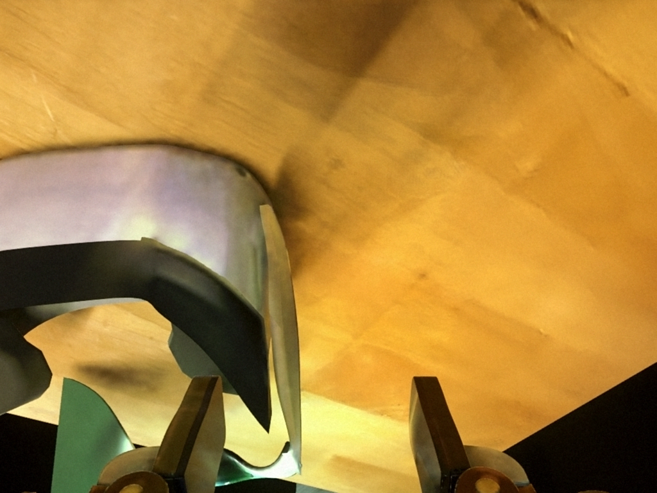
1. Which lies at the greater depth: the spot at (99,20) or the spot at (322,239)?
spot at (322,239)
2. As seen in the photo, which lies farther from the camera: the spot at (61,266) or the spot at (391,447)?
spot at (391,447)
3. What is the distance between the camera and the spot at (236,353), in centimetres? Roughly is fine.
23
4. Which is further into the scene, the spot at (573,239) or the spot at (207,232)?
spot at (573,239)
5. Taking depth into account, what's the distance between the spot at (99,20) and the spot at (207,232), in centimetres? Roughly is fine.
10
